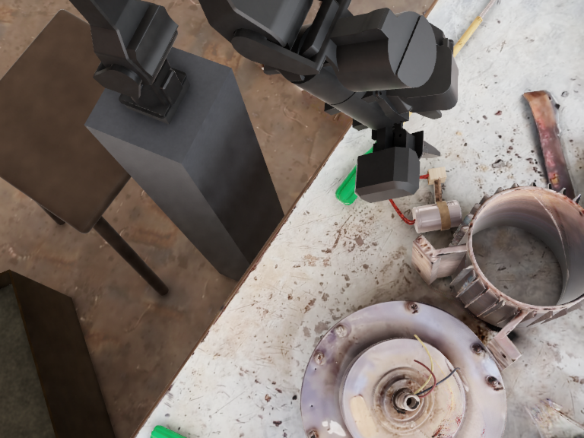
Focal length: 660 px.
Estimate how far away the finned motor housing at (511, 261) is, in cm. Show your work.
Real size ≈ 15.3 cm
Endpoints: (462, 302), (580, 205)
Size in the image = sqrt((580 - 462)^2 + (302 - 205)^2) = 153 px
Distance = focal length * real size / size in the image = 660 * 15.3 / 153 = 66.0 cm
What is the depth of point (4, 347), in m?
1.362
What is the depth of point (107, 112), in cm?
82.2
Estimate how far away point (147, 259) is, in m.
1.645
